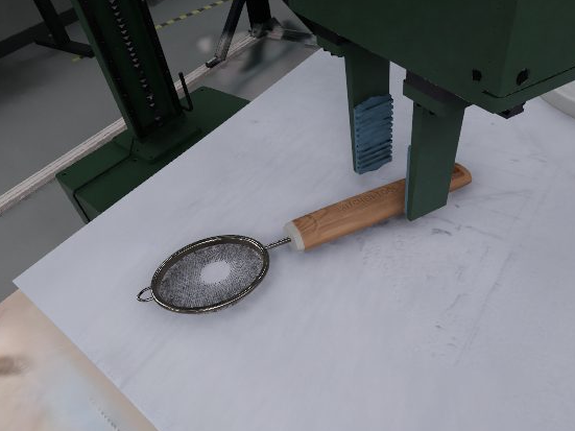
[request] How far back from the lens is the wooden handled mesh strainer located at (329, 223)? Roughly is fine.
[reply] Approx. 25 centimeters
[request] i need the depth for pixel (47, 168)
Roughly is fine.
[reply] Approx. 152 centimeters
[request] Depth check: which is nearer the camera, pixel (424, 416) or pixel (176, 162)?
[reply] Pixel (424, 416)
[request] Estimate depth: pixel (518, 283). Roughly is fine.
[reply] Approx. 23 centimeters
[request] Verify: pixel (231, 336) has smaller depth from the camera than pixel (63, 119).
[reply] Yes
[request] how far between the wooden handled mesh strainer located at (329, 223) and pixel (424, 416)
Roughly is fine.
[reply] Approx. 11 centimeters
